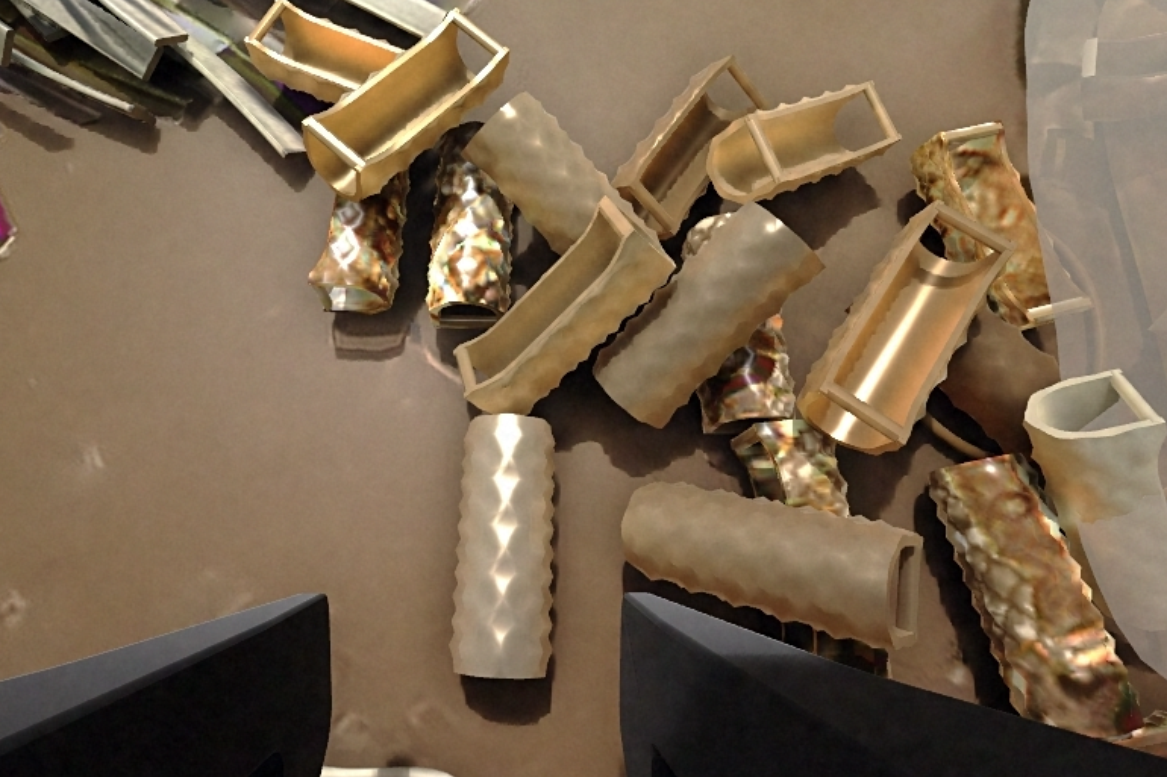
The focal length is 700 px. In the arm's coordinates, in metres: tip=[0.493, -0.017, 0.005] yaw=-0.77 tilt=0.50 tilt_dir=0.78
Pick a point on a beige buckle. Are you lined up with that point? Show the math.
Beige buckle: pixel (499, 541)
Spot straight below the gripper: (480, 642)
Offset right in the picture ≈ 0.002 m
Offset up in the picture ≈ 0.012 m
Picture right, in the arm's axes = (cos(yaw), sin(yaw)) = (cos(-0.77), sin(-0.77)) = (0.718, -0.696)
Picture up, in the arm's axes = (-sin(yaw), cos(yaw)) = (0.696, 0.718)
Move = offset right × picture right + offset up × picture up = 0.002 × (0.718, -0.696) + 0.012 × (0.696, 0.718) = (0.010, 0.007) m
Target = tip + move = (0.493, -0.017) + (0.010, 0.007) = (0.503, -0.010) m
Length of the move = √(0.010² + 0.007²) = 0.012 m
Lined up (within 0.02 m)? 0.012 < 0.02, so yes
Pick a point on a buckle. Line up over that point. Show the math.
Buckle: pixel (888, 323)
Spot straight below the gripper: (480, 642)
Offset right in the picture ≈ 0.060 m
Offset up in the picture ≈ 0.043 m
Picture right, in the arm's axes = (cos(yaw), sin(yaw)) = (cos(-0.77), sin(-0.77)) = (0.718, -0.696)
Picture up, in the arm's axes = (-sin(yaw), cos(yaw)) = (0.696, 0.718)
Move = offset right × picture right + offset up × picture up = 0.060 × (0.718, -0.696) + 0.043 × (0.696, 0.718) = (0.073, -0.011) m
Target = tip + move = (0.493, -0.017) + (0.073, -0.011) = (0.566, -0.028) m
Length of the move = √(0.073² + (-0.011)²) = 0.074 m
Lined up to begin with (within 0.02 m)? 0.074 ≥ 0.02, so no
